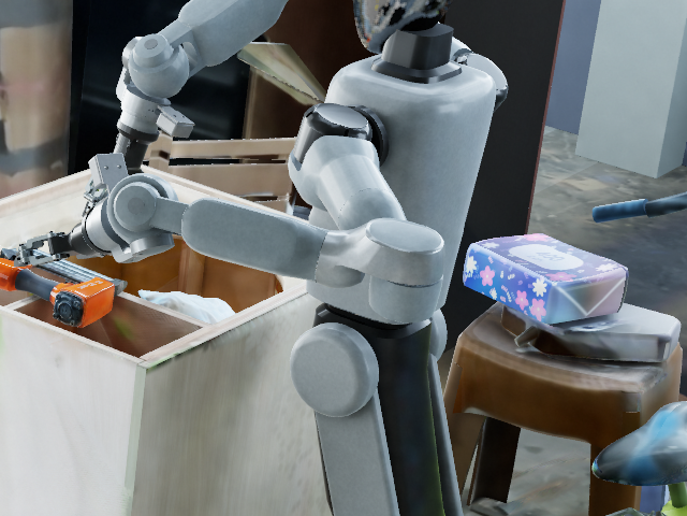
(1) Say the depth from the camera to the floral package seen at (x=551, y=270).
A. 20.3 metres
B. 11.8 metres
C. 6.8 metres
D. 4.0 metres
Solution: D
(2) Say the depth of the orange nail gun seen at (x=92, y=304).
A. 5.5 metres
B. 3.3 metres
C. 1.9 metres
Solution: B
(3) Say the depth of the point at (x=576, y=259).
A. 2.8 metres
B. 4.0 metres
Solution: B
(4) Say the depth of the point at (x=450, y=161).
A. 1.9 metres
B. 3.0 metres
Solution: B
